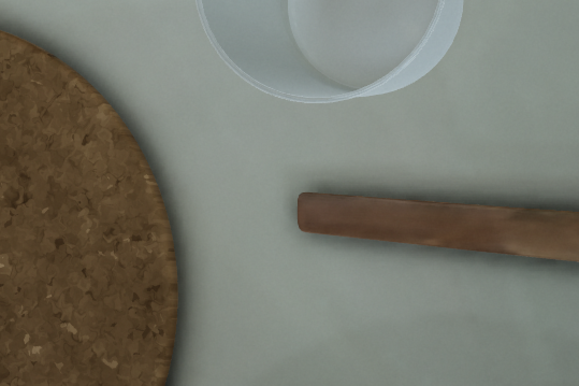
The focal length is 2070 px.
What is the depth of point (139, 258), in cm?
67.5
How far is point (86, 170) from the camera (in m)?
0.685
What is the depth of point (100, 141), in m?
0.685
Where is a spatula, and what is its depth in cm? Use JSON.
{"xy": [438, 219], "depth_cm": 64.6}
